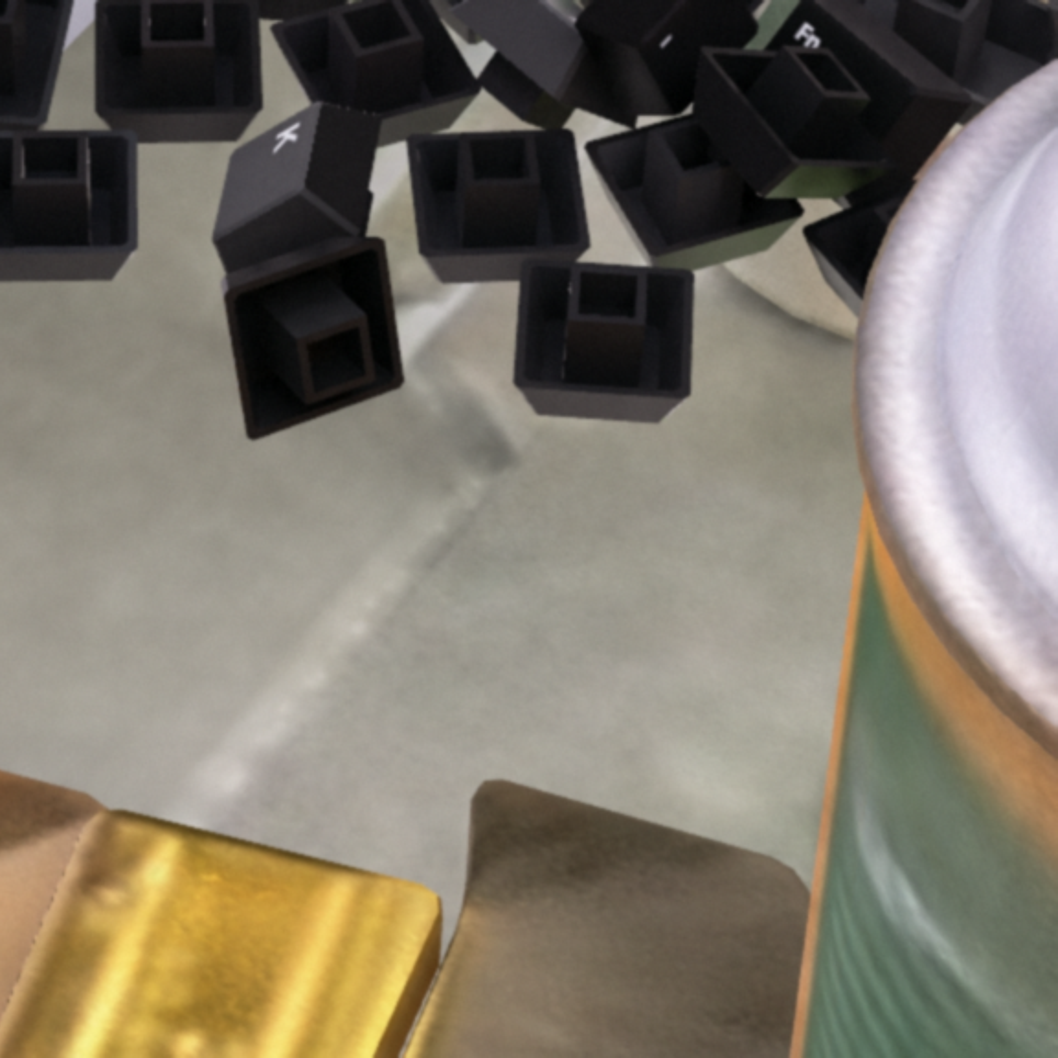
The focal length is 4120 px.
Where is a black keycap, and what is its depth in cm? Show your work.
Position in the image: (495, 225)
Edge pixels: (415, 213), (581, 194)
Span in the image = √((581 − 415)² + (213 − 194)²) = 167 px
Real span ≈ 1.8 cm
Depth = focal length × real span / span in the image = 4120 × 1.8 / 167 = 44.4 cm
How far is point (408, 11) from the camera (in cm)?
45.4
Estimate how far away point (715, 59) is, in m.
0.430
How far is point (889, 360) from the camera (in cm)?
21.0
